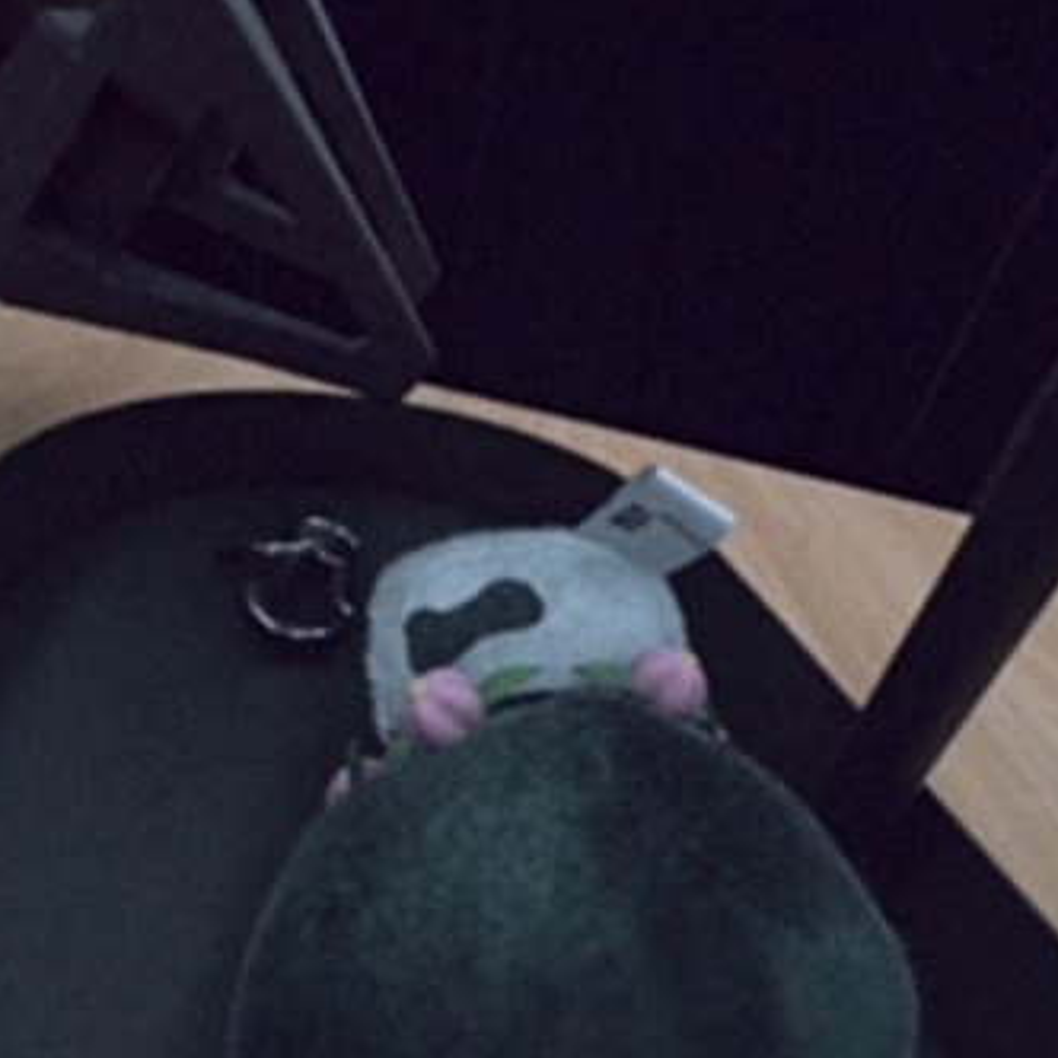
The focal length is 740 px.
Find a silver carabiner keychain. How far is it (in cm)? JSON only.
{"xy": [310, 536], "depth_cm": 18.2}
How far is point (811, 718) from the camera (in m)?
0.14
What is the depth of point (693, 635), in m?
0.18
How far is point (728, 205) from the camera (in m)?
1.04
